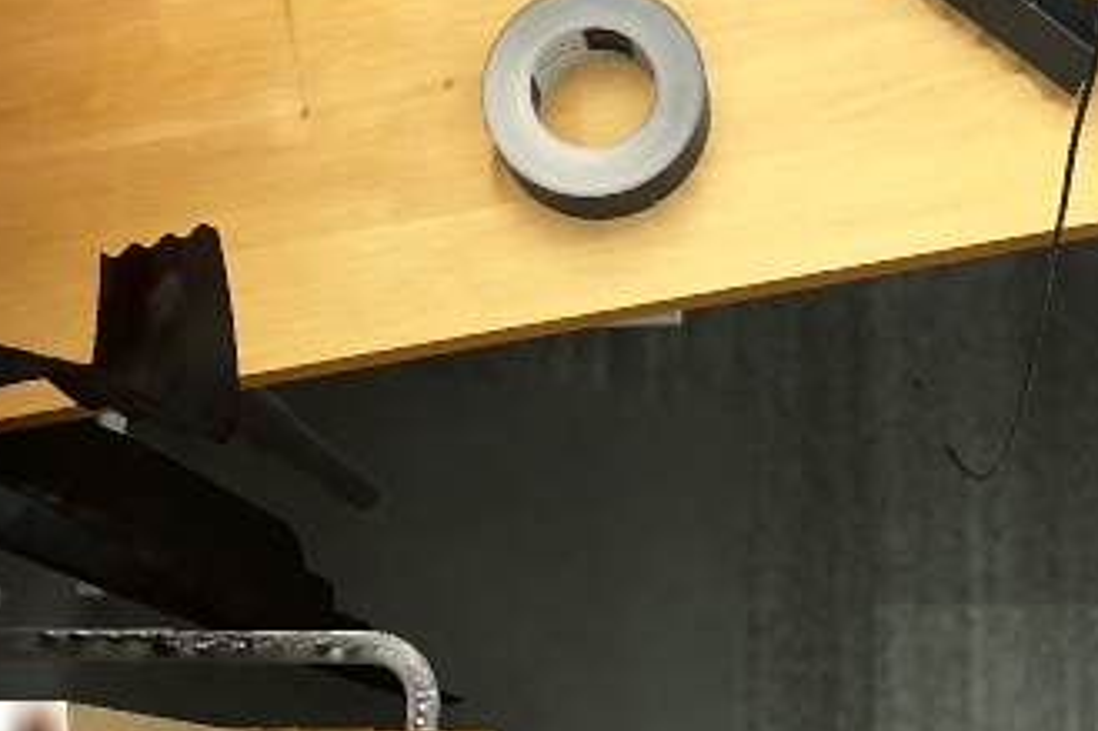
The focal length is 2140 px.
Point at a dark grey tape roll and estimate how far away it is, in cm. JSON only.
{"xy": [512, 121], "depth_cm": 118.3}
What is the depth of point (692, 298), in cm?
120.9
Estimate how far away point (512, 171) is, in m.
1.194
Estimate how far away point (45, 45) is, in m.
1.271
